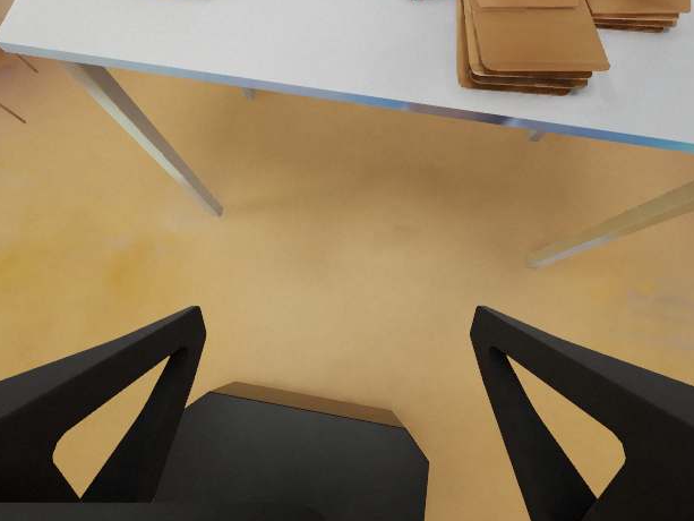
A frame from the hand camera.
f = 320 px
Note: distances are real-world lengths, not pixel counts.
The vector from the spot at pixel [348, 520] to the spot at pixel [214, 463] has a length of 32.7 centimeters.
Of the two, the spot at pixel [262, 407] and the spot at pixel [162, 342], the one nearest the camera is the spot at pixel [162, 342].
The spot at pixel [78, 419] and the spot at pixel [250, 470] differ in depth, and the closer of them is the spot at pixel [78, 419].
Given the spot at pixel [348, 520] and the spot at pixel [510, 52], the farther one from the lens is the spot at pixel [348, 520].
